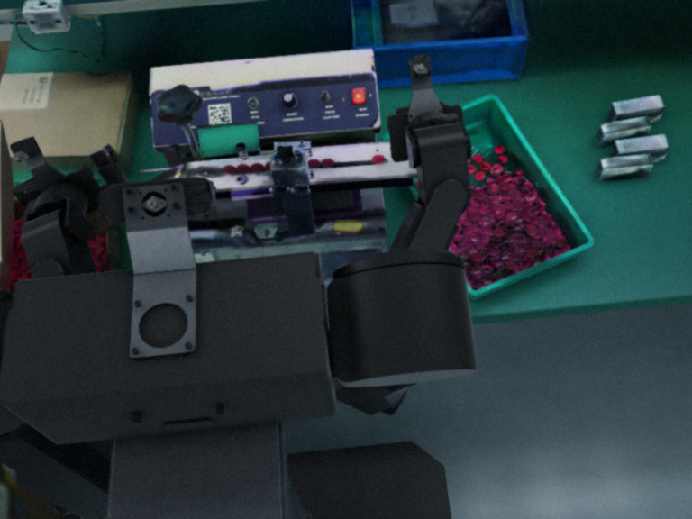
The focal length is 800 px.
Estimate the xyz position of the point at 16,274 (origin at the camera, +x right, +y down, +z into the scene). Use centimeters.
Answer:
(-57.8, 2.6, 142.6)

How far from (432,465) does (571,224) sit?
63.5 cm

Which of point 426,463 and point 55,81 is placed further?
point 426,463

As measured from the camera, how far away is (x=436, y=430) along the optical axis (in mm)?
1994

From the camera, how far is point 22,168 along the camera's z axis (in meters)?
1.500

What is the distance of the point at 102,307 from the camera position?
0.671 metres

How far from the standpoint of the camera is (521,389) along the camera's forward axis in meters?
2.030

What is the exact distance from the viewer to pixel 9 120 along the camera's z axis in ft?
4.960

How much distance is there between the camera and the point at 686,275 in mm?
1360

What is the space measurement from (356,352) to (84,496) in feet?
1.546

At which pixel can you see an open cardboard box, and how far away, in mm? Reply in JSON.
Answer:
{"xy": [0, 208], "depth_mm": 1187}

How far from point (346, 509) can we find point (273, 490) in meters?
1.017

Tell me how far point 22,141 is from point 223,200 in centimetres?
34.3

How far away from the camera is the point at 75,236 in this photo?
1050 millimetres

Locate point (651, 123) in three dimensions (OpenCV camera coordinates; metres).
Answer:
(0.591, -0.262, 1.517)

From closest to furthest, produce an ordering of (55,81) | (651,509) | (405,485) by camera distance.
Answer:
(55,81), (405,485), (651,509)

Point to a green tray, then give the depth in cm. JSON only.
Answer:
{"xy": [493, 124], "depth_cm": 151.9}

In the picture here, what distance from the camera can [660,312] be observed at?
2107mm

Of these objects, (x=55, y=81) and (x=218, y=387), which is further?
(x=55, y=81)
